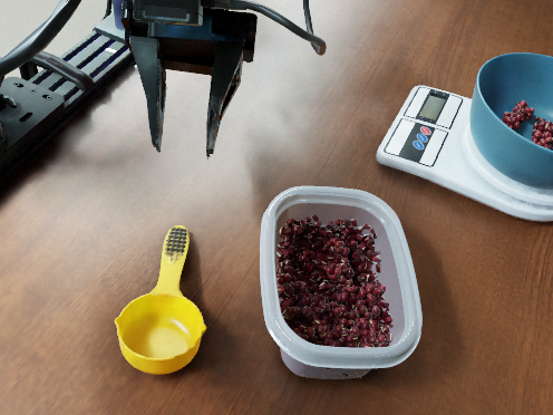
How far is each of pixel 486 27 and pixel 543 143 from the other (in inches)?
12.95

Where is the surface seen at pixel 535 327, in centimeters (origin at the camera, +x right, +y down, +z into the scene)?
(23.5, 10.9, 52.2)

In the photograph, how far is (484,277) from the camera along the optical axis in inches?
21.75

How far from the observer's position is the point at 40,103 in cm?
57.8

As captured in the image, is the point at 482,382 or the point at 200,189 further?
the point at 200,189

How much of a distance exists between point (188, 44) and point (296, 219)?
171 mm

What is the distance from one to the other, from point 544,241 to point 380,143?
0.20 meters

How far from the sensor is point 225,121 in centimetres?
64.9

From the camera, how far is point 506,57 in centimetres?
62.5

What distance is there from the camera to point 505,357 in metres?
0.50

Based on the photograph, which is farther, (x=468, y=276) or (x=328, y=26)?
(x=328, y=26)

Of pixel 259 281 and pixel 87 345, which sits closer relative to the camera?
pixel 87 345

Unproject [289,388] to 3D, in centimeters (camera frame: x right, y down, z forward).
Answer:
(1.0, 14.2, 45.2)

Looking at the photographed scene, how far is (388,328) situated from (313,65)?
0.41 m

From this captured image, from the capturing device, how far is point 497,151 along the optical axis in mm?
566

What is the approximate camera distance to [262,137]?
2.098 ft

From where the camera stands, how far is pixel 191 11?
1.218 feet
